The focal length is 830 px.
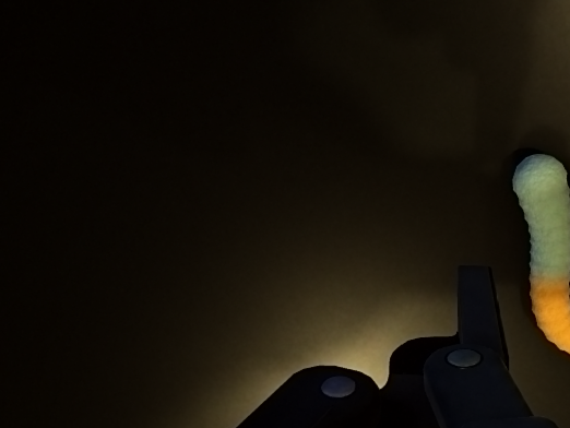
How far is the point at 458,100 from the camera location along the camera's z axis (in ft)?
0.621

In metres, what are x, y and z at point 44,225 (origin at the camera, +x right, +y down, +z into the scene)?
(-0.057, 0.003, 0.217)

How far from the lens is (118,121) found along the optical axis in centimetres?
20.4

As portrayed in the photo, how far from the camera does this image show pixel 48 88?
0.671ft

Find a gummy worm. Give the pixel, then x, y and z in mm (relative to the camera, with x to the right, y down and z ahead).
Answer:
[554,240], at (62, 6, 186)

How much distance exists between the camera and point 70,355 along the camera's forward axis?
229 mm

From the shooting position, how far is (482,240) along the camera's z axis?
0.200 meters

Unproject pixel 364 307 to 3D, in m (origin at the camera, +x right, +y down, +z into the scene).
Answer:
(0.020, 0.024, 0.211)

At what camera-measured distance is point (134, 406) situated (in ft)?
0.759

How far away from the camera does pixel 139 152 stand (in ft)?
0.676

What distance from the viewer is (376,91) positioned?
0.192 meters
